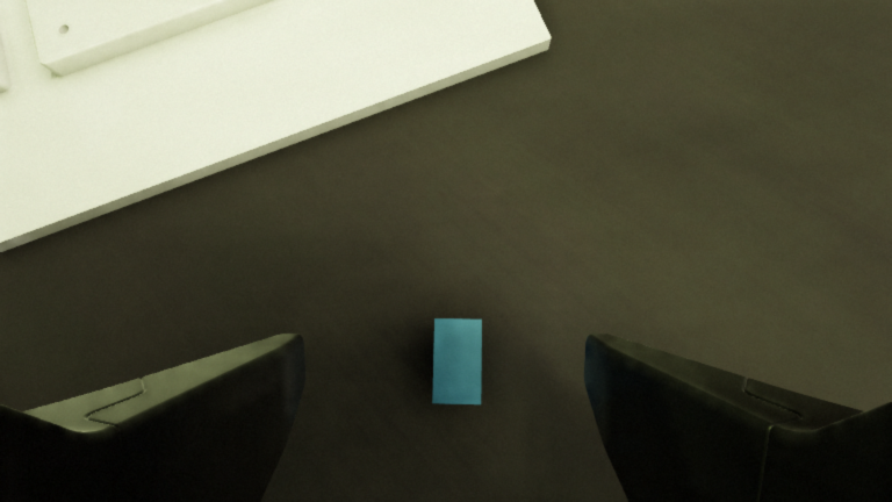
What distance is the blue rectangular plug from the robot's fingertips? (in metres)
The gap between the jaw tips and the blue rectangular plug is about 0.03 metres.
Estimate the distance from the fingertips to the spot at pixel [403, 6]. (in metres)
The spot at pixel [403, 6] sits 0.13 metres from the gripper's fingertips.
In the image, to point at the spot at pixel [373, 116], up or down for the end effector?
For the fingers to point right at the spot at pixel [373, 116], the wrist-cam view says move up.
I'm aiming for the spot at pixel [373, 116]: left or right from here?
To bring the tool in line with the spot at pixel [373, 116], nudge it left.
For alignment with the spot at pixel [239, 8], is a rightward move of the end effector required? Answer yes or no.
no
